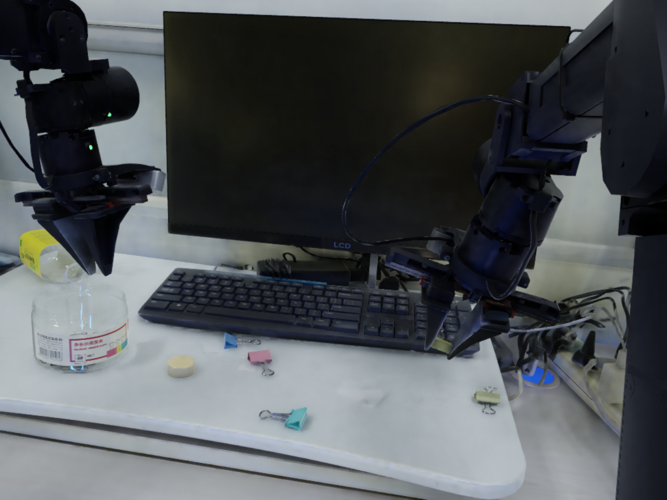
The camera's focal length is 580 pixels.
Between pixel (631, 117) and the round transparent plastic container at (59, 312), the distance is 25.7 in.
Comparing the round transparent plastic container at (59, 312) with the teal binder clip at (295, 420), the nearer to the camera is the teal binder clip.
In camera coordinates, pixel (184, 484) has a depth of 22.2 in.
